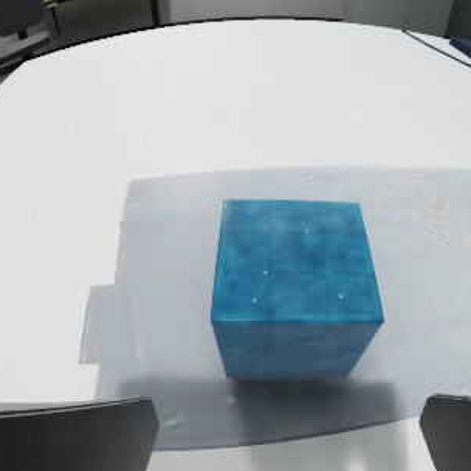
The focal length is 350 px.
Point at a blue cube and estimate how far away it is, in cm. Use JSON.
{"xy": [284, 301], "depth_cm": 11.5}
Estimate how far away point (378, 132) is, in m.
0.288
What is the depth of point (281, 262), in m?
0.124
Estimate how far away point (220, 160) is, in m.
0.252
